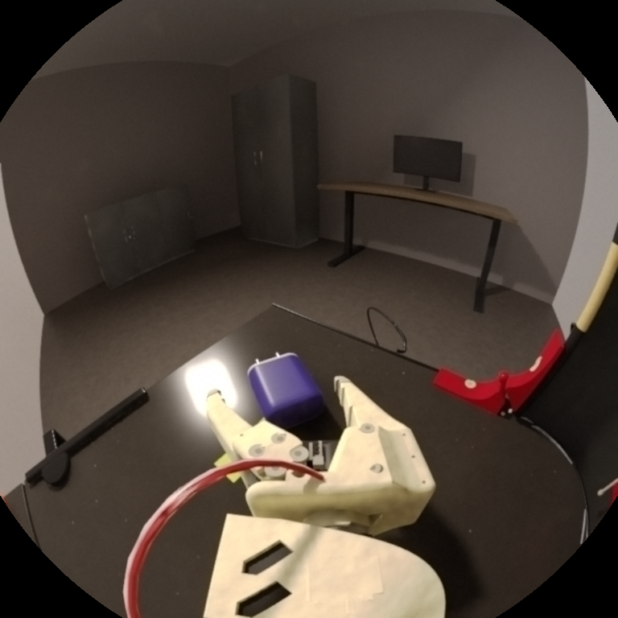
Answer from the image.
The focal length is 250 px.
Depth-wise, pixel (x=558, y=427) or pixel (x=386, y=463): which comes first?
Pixel (x=386, y=463)
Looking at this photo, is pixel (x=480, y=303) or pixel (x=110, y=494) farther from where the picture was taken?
Pixel (x=480, y=303)
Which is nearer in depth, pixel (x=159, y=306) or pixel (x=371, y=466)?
Pixel (x=371, y=466)
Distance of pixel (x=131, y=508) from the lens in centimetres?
9.8 centimetres
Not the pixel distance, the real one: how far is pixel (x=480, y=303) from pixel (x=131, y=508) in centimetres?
205.3 centimetres
